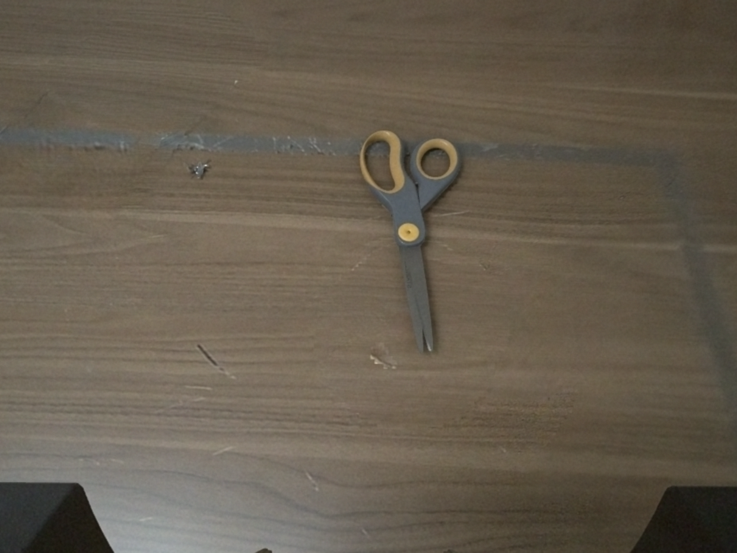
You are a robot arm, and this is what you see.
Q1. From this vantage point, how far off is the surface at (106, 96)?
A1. Roughly 45 centimeters.

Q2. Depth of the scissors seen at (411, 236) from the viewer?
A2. Depth: 38 centimeters.

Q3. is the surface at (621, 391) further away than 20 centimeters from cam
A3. Yes.

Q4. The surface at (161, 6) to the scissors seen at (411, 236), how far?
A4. Close to 38 centimeters.

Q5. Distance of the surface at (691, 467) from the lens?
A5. About 33 centimeters.

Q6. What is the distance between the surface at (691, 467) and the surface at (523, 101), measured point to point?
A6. About 33 centimeters apart.

